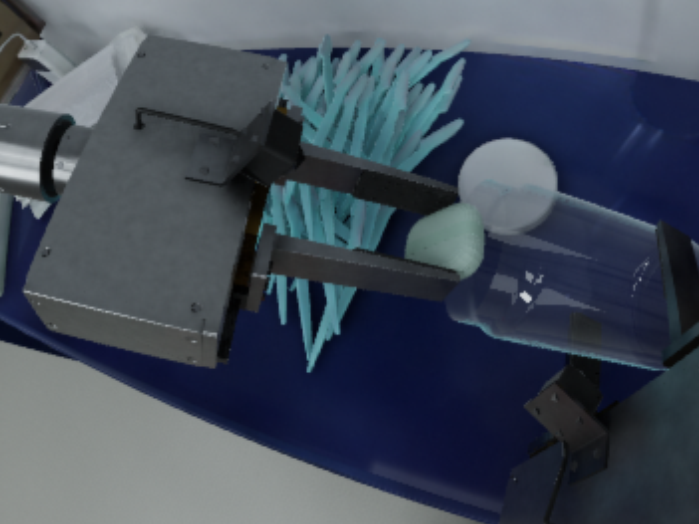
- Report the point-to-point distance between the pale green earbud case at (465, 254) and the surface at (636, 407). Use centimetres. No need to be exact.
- About 11 cm.
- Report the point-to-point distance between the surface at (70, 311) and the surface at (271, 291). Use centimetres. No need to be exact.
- About 27 cm.
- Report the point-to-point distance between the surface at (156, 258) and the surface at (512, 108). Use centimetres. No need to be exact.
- About 35 cm.
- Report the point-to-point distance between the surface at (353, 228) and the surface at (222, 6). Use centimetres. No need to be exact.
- About 33 cm.
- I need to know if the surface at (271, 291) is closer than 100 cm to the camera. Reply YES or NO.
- YES.
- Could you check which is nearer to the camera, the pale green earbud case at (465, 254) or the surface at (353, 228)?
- The pale green earbud case at (465, 254).
